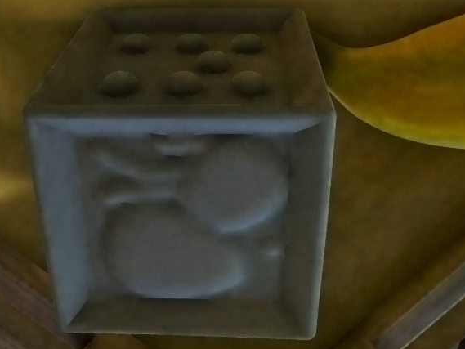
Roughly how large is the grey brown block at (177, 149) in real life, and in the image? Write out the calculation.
Actual span: about 7.4 cm
Opposite edges: (172, 334), (182, 8)
Apparent span = sqrt((182 - 172)^2 + (334 - 8)^2) = 326 px
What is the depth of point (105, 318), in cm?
12.1
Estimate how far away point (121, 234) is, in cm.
11.3
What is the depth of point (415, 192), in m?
0.170
